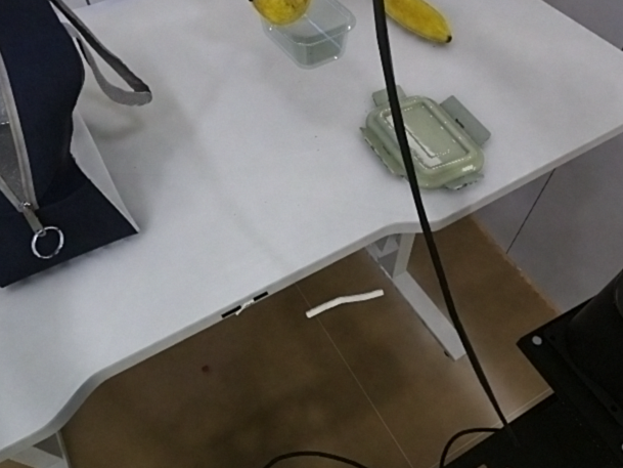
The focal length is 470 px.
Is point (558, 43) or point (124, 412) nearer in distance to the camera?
point (558, 43)

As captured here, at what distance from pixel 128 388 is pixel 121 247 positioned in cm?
82.5

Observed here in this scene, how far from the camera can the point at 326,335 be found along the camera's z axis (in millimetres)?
1234

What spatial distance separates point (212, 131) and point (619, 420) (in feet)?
1.647

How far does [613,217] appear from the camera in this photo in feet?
3.250

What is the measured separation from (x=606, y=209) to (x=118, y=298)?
39.13 inches

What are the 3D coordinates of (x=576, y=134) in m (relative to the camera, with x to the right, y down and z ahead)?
(0.316, -0.116, 0.563)

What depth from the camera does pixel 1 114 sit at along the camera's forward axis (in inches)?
22.30

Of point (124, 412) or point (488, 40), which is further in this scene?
point (124, 412)

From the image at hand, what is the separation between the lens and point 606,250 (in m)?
1.037

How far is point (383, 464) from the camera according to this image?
1033mm

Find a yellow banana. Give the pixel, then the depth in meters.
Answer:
(411, 17), 0.671 meters

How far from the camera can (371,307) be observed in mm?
1281

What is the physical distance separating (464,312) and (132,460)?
2.998 ft

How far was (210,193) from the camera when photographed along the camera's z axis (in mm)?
519

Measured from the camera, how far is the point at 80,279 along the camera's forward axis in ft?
1.499

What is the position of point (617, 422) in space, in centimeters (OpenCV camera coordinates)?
(24.1, 14.9, 35.0)

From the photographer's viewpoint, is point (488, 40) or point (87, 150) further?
point (488, 40)
